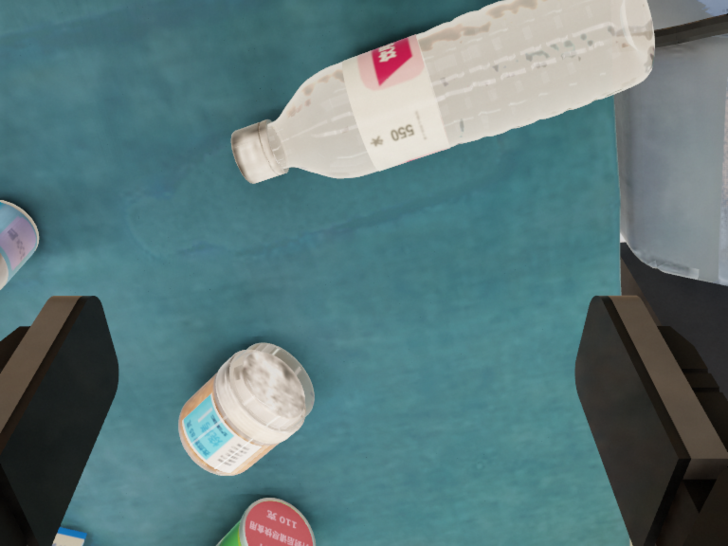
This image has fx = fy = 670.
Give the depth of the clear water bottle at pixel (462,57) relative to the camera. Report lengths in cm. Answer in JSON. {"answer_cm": 33}
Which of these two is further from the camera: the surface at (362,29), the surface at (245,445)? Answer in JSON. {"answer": "surface at (245,445)"}
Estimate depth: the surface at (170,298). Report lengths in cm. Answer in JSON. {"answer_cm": 48}
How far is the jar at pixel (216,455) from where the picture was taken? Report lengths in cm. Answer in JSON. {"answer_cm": 47}
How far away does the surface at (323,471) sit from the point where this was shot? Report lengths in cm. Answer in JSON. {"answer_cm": 58}
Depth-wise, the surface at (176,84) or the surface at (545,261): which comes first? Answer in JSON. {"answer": "surface at (176,84)"}
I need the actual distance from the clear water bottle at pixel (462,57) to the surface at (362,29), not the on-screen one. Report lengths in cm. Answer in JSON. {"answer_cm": 8}
